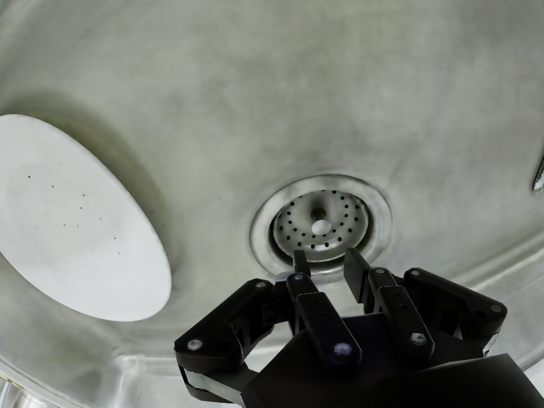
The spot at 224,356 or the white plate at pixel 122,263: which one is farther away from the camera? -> white plate at pixel 122,263
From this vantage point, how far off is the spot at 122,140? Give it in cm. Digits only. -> 14.1
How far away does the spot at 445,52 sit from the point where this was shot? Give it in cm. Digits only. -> 11.0
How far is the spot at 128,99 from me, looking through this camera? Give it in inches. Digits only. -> 5.0
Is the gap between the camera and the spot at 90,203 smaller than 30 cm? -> yep
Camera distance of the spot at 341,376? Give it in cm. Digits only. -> 6.1
